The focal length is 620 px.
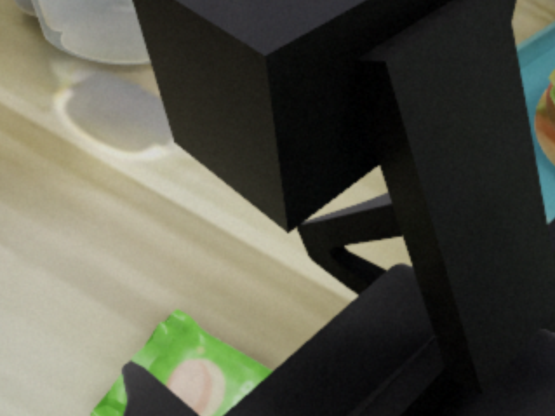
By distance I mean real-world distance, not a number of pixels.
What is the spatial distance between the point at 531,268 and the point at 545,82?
12.92 inches

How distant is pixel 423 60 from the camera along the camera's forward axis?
62mm

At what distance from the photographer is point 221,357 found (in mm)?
251

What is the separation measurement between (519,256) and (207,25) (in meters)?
0.049

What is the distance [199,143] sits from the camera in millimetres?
77

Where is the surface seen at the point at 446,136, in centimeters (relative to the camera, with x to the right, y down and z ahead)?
(1.9, -0.8, 6.6)

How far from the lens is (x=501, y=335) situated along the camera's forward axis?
81mm

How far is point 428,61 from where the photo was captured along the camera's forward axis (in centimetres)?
6.2

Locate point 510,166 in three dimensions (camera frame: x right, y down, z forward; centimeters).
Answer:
(2.9, -0.5, 7.4)

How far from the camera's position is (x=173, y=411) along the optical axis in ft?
0.401

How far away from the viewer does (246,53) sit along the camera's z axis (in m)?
0.056

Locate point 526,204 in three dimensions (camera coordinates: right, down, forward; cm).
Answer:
(3.3, -0.1, 7.8)

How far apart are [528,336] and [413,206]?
1.25 inches

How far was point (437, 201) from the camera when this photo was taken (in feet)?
0.221

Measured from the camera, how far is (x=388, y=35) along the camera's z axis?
6.4cm
